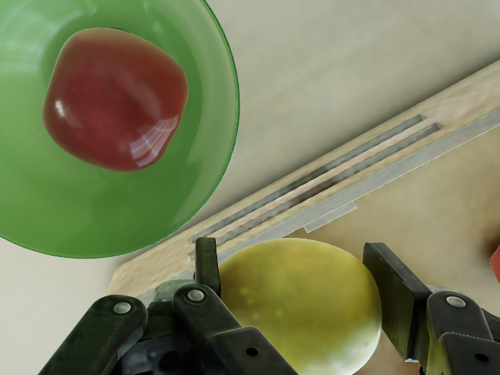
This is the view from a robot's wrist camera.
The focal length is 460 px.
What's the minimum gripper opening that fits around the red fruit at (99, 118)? It measures about 69 millimeters.
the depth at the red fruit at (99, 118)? That's 222 millimeters.
